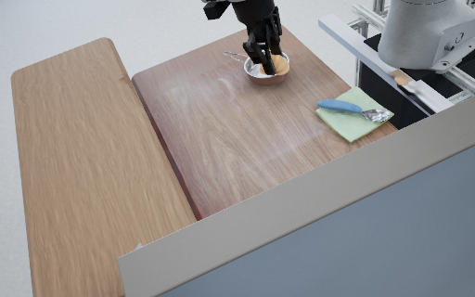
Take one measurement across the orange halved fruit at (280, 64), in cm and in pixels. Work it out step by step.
Real span ≈ 4.1 cm
Endpoints: (278, 54), (283, 74)
Span in the image = sqrt((283 - 278)^2 + (74 - 54)^2) = 21 px
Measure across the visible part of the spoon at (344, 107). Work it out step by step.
Real span ≈ 13.2 cm
Endpoints: (318, 101), (387, 118)
Span in the image = sqrt((387 - 318)^2 + (118 - 101)^2) = 71 px
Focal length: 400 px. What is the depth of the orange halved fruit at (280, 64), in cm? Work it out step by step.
Distance from the camera = focal length * real span / span in the image = 400 * 4.1 / 21 = 78.1 cm
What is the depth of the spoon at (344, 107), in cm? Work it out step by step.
Distance from the camera = focal length * real span / span in the image = 400 * 13.2 / 71 = 74.4 cm
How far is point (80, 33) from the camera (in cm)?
245.5
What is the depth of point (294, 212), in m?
0.41
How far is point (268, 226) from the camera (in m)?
0.40
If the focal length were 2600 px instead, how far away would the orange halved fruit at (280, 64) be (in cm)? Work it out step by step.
Distance from the camera = focal length * real span / span in the image = 2600 * 4.1 / 21 = 507.6 cm
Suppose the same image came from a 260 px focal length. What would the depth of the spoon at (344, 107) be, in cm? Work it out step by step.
Distance from the camera = focal length * real span / span in the image = 260 * 13.2 / 71 = 48.3 cm
